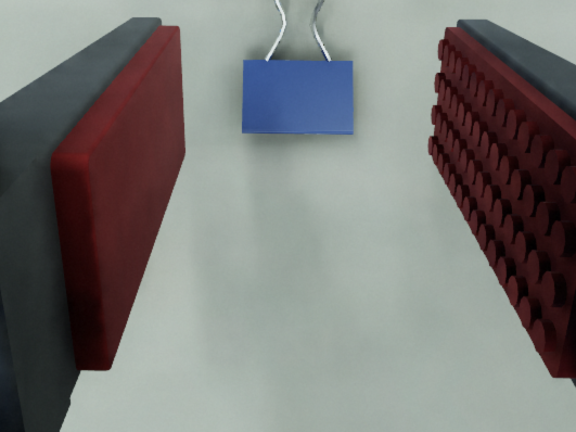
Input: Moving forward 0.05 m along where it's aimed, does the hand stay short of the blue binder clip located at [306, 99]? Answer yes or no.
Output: yes
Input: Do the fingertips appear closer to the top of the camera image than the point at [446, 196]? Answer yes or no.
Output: yes
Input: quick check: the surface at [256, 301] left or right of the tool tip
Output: left
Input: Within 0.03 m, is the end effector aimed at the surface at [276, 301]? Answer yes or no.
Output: no
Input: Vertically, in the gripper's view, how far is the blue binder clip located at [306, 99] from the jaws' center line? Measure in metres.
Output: down by 0.020
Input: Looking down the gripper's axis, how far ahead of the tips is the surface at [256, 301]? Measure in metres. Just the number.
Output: 0.063
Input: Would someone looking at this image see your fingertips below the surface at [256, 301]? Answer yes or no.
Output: no
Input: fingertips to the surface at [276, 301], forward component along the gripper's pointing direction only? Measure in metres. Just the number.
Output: 0.063
